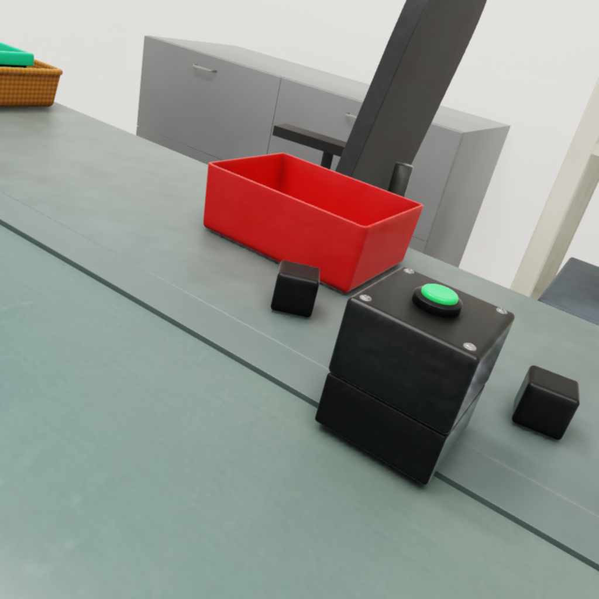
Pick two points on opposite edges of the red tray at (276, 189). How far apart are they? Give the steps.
Real size ~ 18.7 cm
Edge pixels: (206, 182), (404, 256)
Size in pixels = sqrt((404 - 206)**2 + (256 - 182)**2) = 211 px
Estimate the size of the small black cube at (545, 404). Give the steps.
Real size ~ 3.8 cm
Edge pixels: (535, 431), (558, 374)
Size in pixels = sqrt((558 - 535)**2 + (431 - 374)**2) = 61 px
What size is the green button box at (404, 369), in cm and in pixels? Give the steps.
Real size ~ 9.4 cm
Edge pixels: (369, 452), (442, 282)
Size in pixels = sqrt((442 - 369)**2 + (452 - 282)**2) = 185 px
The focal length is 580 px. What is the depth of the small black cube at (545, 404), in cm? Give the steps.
Depth = focal length * real size / size in pixels = 580 * 3.8 / 61 = 36.1 cm
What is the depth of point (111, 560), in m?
0.220
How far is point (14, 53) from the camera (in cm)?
72.7
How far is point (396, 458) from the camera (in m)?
0.290
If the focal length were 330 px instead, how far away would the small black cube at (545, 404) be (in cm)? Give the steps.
Depth = focal length * real size / size in pixels = 330 * 3.8 / 61 = 20.6 cm
